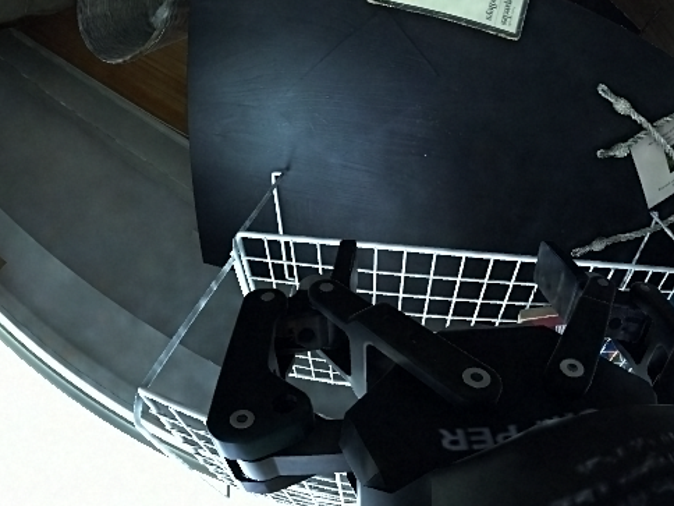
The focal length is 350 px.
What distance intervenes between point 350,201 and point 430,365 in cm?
44.8

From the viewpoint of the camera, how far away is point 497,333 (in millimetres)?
90

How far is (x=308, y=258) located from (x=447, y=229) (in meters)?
0.234

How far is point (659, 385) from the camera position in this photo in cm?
6.7

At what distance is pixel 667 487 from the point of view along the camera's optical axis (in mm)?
21

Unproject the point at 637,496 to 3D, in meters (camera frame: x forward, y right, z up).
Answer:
(0.023, 0.033, -0.029)

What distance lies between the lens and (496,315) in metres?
0.595

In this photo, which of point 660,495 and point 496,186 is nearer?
point 660,495

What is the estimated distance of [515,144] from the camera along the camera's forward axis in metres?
0.403

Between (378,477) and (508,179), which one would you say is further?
(508,179)

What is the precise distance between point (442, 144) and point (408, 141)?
0.144 ft

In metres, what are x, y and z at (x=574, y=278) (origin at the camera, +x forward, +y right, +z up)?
(0.114, 0.090, -0.011)

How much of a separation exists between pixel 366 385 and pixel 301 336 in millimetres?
27

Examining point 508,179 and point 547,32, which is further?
point 508,179

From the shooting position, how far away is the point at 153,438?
210 millimetres

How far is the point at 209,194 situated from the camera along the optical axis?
554mm

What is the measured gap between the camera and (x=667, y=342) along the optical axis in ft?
0.247
